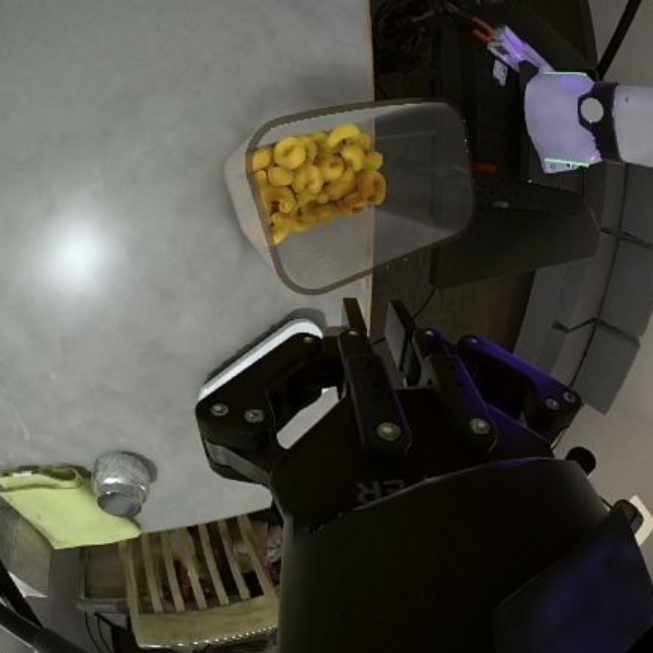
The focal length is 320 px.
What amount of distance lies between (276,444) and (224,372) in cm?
25.5

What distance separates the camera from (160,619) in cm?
50.6

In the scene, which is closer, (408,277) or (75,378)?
(75,378)

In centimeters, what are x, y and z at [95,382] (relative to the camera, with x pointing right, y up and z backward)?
(-25.8, -6.7, -29.0)

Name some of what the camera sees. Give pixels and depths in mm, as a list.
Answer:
- wooden chair (223,629): 530 mm
- puff (363,185): 274 mm
- clear container (414,211): 264 mm
- silver round jar (122,476): 309 mm
- yellow-green cloth (48,507): 294 mm

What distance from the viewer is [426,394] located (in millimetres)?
98

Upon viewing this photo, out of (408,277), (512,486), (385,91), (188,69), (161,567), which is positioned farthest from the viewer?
(408,277)

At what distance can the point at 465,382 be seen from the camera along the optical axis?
3.66 inches

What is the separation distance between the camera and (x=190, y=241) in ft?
0.913

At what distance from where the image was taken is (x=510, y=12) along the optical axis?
0.997 feet

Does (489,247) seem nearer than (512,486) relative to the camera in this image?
No

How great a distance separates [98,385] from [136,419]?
64mm

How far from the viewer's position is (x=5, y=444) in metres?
0.255

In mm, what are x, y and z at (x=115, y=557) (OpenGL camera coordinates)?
(-751, -860, -769)

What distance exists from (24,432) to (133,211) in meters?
0.326

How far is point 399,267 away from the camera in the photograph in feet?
4.428

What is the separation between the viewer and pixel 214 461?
0.288 ft

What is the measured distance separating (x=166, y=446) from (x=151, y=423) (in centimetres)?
4.4
